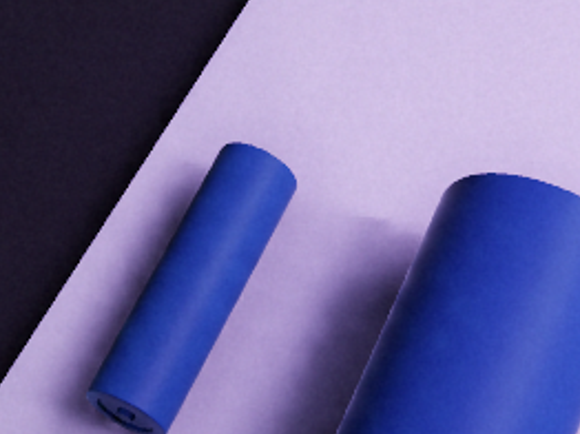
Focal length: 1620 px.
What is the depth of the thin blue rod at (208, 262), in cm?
26.6
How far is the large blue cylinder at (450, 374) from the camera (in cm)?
23.7
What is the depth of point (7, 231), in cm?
28.6
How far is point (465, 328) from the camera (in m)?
0.23
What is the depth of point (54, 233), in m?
0.28
